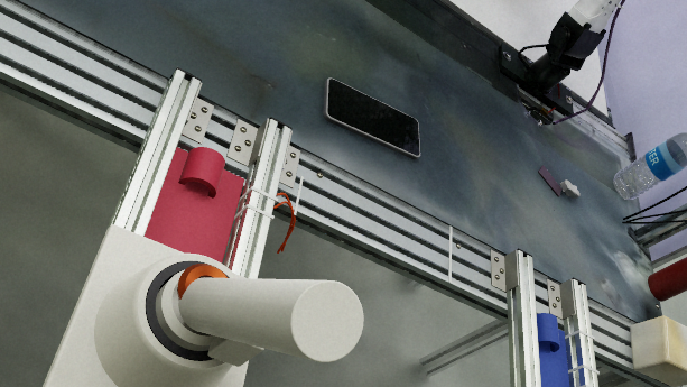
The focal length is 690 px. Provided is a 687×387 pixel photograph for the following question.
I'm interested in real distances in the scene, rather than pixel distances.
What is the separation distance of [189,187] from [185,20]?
0.802 feet

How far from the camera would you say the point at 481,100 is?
1213 millimetres

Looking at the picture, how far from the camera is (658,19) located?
1.594 metres

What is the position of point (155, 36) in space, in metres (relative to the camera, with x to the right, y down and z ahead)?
(-0.224, -0.189, 0.855)

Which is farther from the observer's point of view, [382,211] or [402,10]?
[402,10]

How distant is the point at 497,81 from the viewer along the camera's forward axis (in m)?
1.277

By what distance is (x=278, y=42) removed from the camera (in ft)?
3.208

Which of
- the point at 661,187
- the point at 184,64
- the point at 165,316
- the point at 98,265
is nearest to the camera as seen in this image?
the point at 165,316

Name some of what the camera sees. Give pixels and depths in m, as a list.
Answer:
- water bottle [677, 148]: 1.238 m
- phone [347, 114]: 0.972 m

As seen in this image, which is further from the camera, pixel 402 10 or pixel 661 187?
pixel 661 187

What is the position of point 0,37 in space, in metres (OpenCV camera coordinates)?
(-0.347, -0.159, 0.743)

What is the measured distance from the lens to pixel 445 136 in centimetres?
109.8

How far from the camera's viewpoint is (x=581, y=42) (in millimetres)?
1248

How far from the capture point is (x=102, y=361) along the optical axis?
0.596m

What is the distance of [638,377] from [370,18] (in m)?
0.747

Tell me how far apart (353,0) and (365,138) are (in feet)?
0.921

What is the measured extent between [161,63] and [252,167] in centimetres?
16.3

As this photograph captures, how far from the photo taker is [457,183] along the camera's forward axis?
41.63 inches
